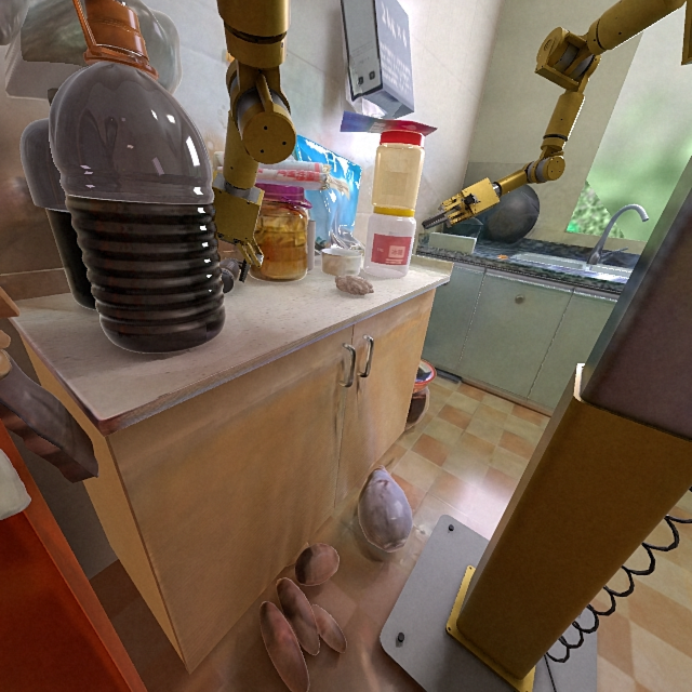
**Question:** I'm trying to figure out if the rubber gloves located at x=38, y=418 or the spot at x=216, y=417 is closer to the camera. Which?
**Answer:** the rubber gloves located at x=38, y=418

**Question:** I'm trying to figure out if the sweet potato located at x=338, y=639 or the large bottle located at x=129, y=228 is closer to the camera. Which?
**Answer:** the large bottle

**Question:** I'm trying to figure out if the spot at x=248, y=599 or the spot at x=213, y=227 is closer to the camera. Which?
**Answer:** the spot at x=213, y=227

**Question:** I'm trying to figure out if the spot at x=584, y=428 or the spot at x=266, y=227 is closer to the camera. Which?
**Answer:** the spot at x=584, y=428

**Question:** I'm trying to figure out if the spot at x=591, y=509 or the spot at x=345, y=164 is closer to the camera. Which?
**Answer:** the spot at x=591, y=509

**Question:** The sweet potato located at x=338, y=639 and the rubber gloves located at x=38, y=418: distance?
**Answer:** approx. 81.5 centimeters

**Question:** Straight-line distance, the large bottle located at x=129, y=228 to the spot at x=266, y=227?
**Answer:** approx. 39.2 centimeters

